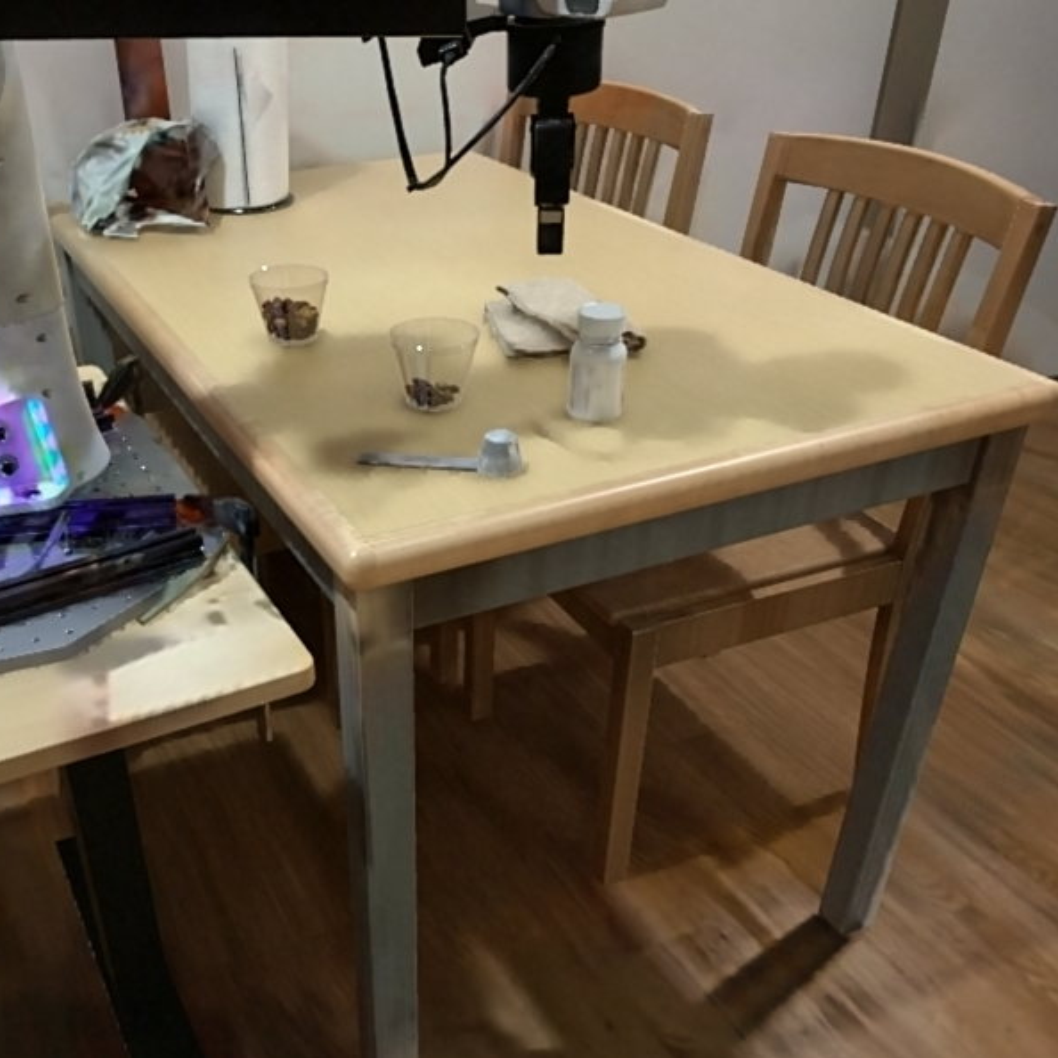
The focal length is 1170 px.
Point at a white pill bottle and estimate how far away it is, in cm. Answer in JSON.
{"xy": [585, 403], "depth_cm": 108.5}
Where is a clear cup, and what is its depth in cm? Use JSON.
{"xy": [430, 341], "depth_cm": 115.3}
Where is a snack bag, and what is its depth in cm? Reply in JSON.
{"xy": [129, 157], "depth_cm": 165.5}
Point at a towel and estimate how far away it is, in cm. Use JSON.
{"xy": [524, 335], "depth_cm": 125.4}
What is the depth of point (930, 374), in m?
1.168
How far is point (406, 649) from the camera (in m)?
1.003
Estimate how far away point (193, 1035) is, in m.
1.370
